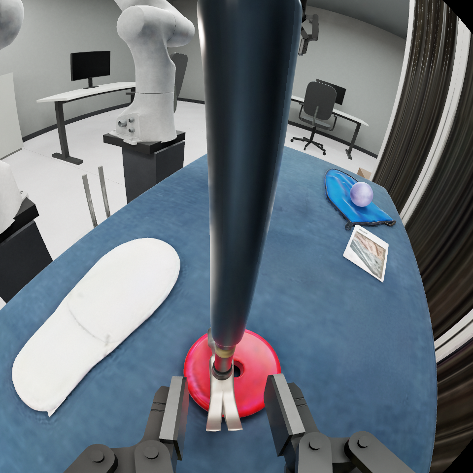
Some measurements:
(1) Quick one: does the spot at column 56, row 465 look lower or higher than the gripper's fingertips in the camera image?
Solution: In the camera image, the spot at column 56, row 465 appears lower than the gripper's fingertips.
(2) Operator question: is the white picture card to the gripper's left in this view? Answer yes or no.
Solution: No
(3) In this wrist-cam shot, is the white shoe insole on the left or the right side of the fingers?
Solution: Hmm, left.
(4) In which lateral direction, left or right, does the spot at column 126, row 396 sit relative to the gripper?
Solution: From what I can see, left.
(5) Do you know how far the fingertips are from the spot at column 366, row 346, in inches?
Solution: Around 9.6 inches to the spot at column 366, row 346.
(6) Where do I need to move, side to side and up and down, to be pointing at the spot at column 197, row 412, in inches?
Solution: Shift it 0.8 inches left and 3.9 inches down.
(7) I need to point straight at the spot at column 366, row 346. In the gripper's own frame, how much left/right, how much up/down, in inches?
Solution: It's 7.7 inches right and 3.6 inches down in the gripper's frame.
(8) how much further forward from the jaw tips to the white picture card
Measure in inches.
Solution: 10.9 inches forward.
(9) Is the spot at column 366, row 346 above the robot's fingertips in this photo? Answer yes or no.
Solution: Yes.
